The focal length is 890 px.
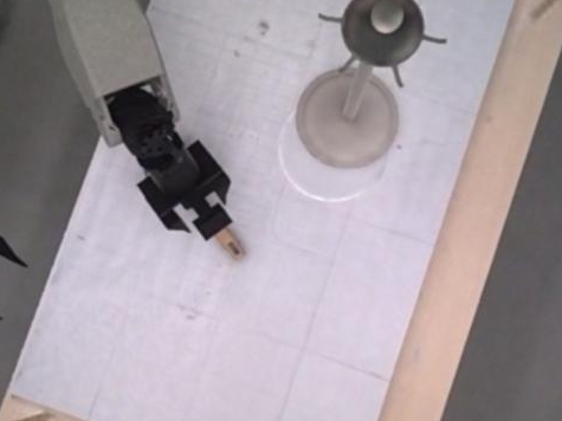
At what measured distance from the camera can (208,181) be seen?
45.20 inches

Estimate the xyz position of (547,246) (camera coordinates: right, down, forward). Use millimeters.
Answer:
(563, 77, 1902)

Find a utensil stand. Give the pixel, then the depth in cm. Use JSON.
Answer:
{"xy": [337, 105], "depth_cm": 127.0}

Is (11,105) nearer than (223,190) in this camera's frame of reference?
No

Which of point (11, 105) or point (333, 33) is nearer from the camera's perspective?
point (333, 33)

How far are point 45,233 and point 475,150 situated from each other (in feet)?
3.22

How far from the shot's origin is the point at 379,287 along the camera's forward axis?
126.0 cm

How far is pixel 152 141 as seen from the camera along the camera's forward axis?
1.04 meters

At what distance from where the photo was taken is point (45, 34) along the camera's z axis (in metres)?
1.94

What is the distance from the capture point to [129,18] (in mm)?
1020

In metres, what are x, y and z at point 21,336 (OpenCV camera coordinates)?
(-0.545, 0.265, 1.859)

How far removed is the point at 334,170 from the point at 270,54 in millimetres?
192

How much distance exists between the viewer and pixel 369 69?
1.02 metres

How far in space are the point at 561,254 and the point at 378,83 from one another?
80.9 centimetres

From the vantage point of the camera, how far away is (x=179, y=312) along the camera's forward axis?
1.25 m

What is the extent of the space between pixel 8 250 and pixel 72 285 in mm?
200

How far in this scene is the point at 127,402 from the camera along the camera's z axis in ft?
4.04
